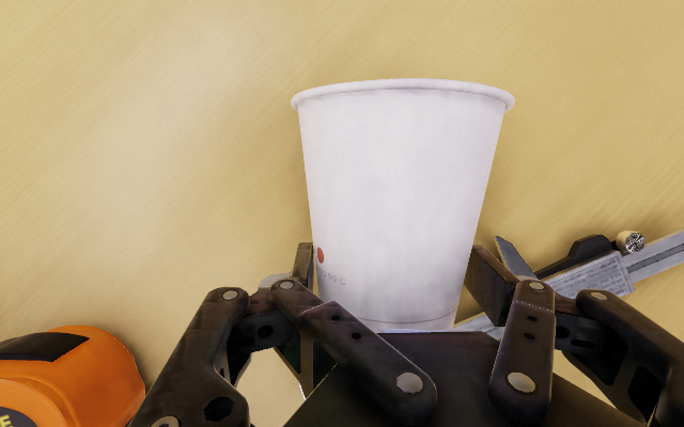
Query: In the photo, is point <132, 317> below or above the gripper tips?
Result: below
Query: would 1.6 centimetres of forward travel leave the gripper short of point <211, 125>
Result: yes
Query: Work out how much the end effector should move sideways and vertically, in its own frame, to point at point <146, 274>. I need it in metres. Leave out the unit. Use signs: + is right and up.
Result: [-0.131, -0.016]
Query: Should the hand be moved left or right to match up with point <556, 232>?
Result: right
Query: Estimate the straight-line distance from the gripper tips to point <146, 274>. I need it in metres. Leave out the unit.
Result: 0.133
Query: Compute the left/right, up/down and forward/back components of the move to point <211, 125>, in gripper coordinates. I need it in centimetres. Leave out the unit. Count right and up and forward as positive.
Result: [-9.5, 6.2, 3.3]
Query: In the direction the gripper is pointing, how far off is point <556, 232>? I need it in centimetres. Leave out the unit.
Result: 1.6
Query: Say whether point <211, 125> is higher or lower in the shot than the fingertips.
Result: higher
